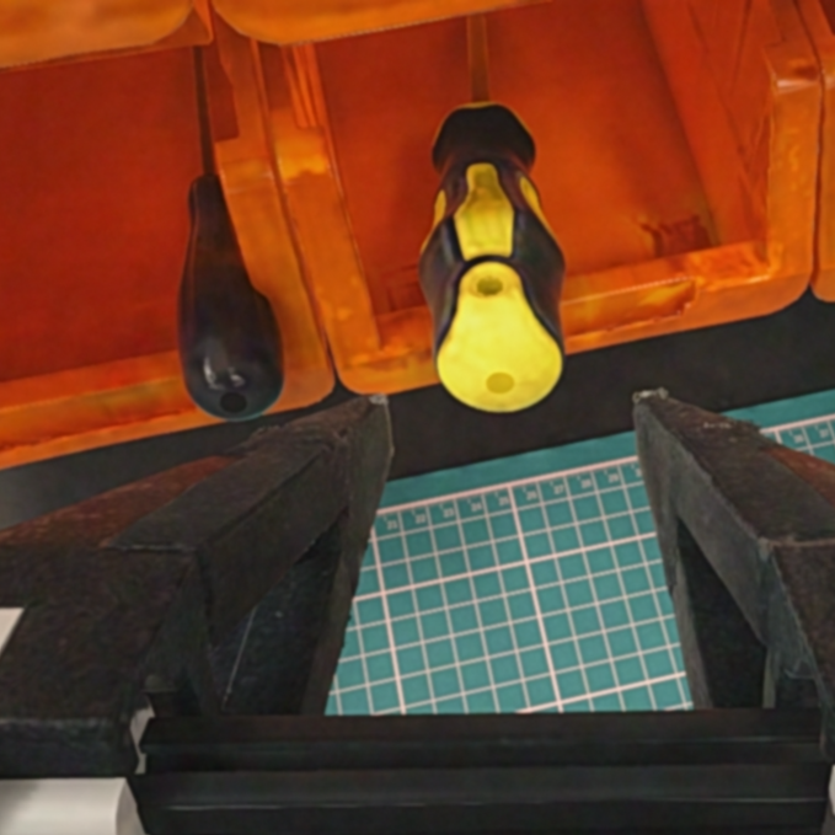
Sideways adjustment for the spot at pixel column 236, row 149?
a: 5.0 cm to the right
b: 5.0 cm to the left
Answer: b
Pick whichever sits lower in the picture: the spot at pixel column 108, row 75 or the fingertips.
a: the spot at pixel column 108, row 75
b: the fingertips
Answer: b
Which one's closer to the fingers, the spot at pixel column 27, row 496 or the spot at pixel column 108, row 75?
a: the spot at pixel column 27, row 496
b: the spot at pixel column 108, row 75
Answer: b
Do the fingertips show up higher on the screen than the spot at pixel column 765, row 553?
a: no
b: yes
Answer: b
